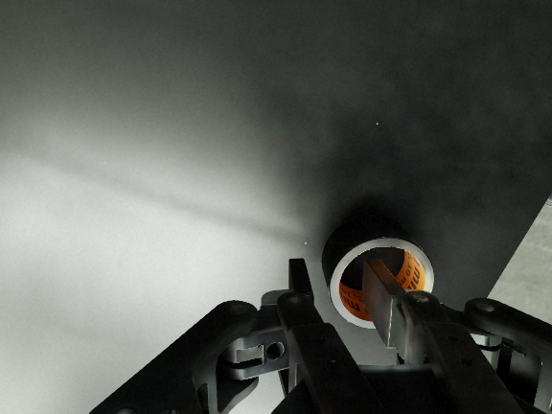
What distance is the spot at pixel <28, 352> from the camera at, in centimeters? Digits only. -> 20.1
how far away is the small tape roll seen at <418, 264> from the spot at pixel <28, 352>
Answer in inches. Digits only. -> 8.2
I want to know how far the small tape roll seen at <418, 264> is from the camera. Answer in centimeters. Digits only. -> 16.6
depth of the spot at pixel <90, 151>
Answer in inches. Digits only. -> 6.5
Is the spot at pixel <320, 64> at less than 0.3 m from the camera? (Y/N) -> Y.
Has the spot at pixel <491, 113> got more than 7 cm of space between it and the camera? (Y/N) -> Y.
